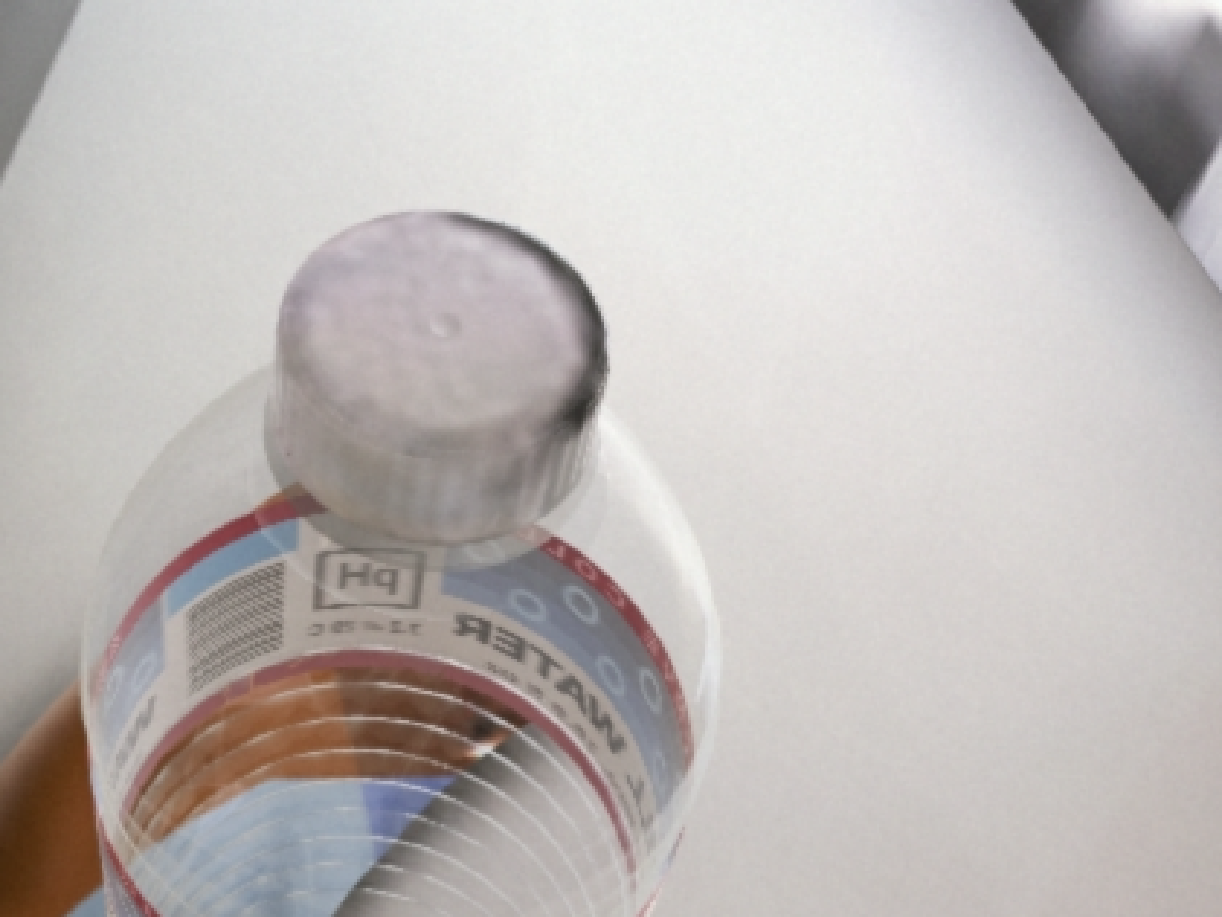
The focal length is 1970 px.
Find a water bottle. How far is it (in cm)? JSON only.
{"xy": [314, 901], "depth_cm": 17.6}
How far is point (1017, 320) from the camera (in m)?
0.43
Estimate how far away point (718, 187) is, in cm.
44.8
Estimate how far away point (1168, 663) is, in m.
0.38
